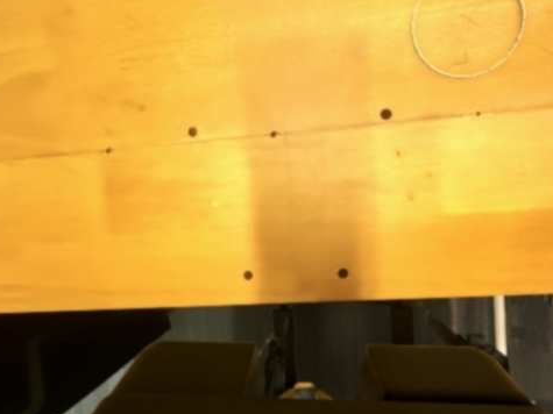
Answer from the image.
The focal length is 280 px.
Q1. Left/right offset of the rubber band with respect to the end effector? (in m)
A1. right: 0.157

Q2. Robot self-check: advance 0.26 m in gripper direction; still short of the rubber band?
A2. no

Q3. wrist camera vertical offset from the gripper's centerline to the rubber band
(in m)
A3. up: 0.202

